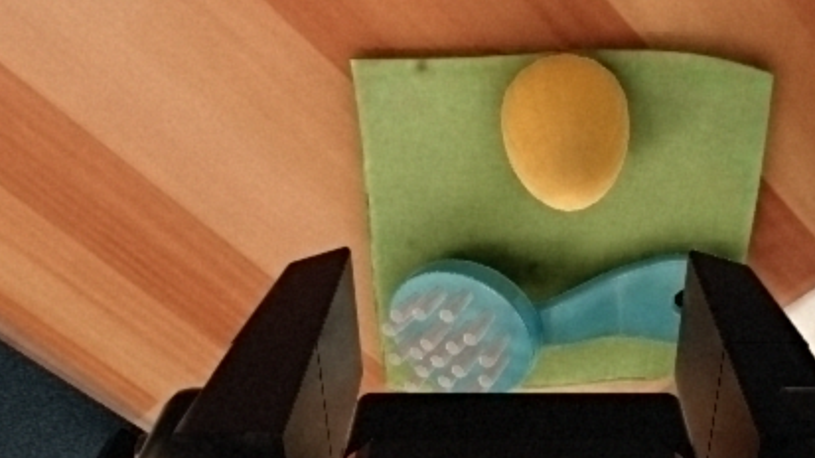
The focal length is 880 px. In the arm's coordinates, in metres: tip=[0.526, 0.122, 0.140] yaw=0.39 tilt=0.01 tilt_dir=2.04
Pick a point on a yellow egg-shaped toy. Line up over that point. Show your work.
Yellow egg-shaped toy: at (583, 109)
Going straight down, the gripper lands at: (508, 117)
Error right in the picture ≈ 0.017 m
Error up in the picture ≈ 0.007 m
Picture right, in the arm's axes = (cos(yaw), sin(yaw)) = (cos(0.39), sin(0.39)) = (0.925, 0.380)
Picture up, in the arm's axes = (-sin(yaw), cos(yaw)) = (-0.380, 0.925)
Move = error right × picture right + error up × picture up = 0.017 × (0.925, 0.380) + 0.007 × (-0.380, 0.925) = (0.013, 0.013) m
New position = tip + move = (0.526, 0.122) + (0.013, 0.013) = (0.539, 0.135) m
Distance to move = √(0.013² + 0.013²) = 0.018 m
Lined up before moving (within 0.02 m)? 0.018 < 0.02, so yes
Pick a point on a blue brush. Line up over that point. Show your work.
Blue brush: at (492, 326)
Going straight down, the gripper lands at: (508, 117)
Error right in the picture ≈ -0.004 m
Error up in the picture ≈ -0.057 m
Picture right, in the arm's axes = (cos(yaw), sin(yaw)) = (cos(0.39), sin(0.39)) = (0.925, 0.380)
Picture up, in the arm's axes = (-sin(yaw), cos(yaw)) = (-0.380, 0.925)
Move = error right × picture right + error up × picture up = -0.004 × (0.925, 0.380) + (-0.057) × (-0.380, 0.925) = (0.018, -0.054) m
New position = tip + move = (0.526, 0.122) + (0.018, -0.054) = (0.544, 0.068) m
Distance to move = √(0.018² + (-0.054)²) = 0.057 m
Lined up before moving (within 0.02 m)? 0.057 ≥ 0.02, so no
